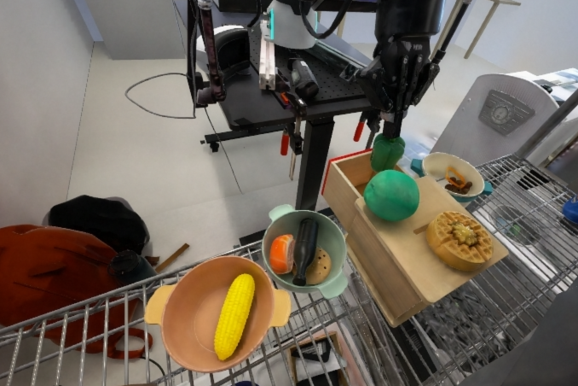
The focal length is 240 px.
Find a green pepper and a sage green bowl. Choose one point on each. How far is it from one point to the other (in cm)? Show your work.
Green pepper: pixel (390, 148), depth ≈ 34.8 cm
Sage green bowl: pixel (337, 252), depth ≈ 36.7 cm
Offset in the image plane ≈ 17.3 cm
Depth offset = 36.7 - 34.8 = 1.9 cm
Total distance = sqrt(offset in the image plane^2 + depth offset^2) = sqrt(17.3^2 + 1.9^2) = 17.4 cm
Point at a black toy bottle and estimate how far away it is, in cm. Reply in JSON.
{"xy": [304, 236], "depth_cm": 34.2}
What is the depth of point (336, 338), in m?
0.62
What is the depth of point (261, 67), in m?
0.61
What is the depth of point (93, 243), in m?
0.78
